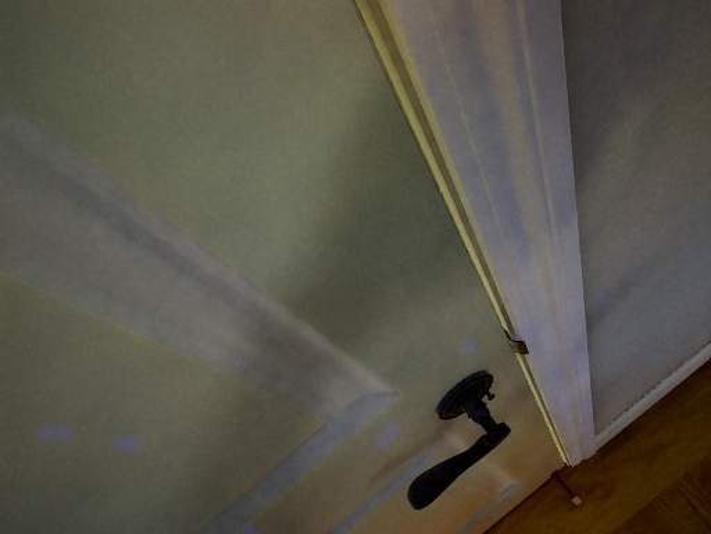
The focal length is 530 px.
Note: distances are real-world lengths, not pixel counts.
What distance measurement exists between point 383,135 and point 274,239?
0.07m

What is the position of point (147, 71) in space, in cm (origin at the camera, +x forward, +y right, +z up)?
(15.9, -6.2, 5.9)

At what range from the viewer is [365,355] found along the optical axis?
0.35 m

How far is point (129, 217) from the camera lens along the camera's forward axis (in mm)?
197

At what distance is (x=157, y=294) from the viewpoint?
0.23 metres

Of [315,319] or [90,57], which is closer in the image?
[90,57]

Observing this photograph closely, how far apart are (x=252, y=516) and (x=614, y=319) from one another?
1.477 ft

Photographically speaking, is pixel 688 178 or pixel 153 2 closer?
pixel 153 2

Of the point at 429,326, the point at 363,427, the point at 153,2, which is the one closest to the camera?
the point at 153,2

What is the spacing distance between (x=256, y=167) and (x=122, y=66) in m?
0.06

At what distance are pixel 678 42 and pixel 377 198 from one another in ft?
0.68

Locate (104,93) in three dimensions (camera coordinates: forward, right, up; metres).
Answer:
(0.157, -0.074, 0.051)

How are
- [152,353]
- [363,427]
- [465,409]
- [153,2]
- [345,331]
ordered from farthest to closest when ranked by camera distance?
[465,409] → [363,427] → [345,331] → [152,353] → [153,2]

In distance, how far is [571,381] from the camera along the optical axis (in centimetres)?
65.1

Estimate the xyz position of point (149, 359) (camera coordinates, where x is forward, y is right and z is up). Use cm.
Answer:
(24.3, -9.5, -4.2)

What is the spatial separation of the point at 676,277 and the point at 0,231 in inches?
27.21

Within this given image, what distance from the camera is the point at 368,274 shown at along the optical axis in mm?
291

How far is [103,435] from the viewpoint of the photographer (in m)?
0.26

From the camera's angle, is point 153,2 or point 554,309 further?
point 554,309

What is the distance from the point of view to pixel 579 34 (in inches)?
9.96

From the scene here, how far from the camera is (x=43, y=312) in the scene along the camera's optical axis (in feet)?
0.64

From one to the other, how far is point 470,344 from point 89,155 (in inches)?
13.28

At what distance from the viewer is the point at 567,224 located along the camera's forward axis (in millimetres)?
348
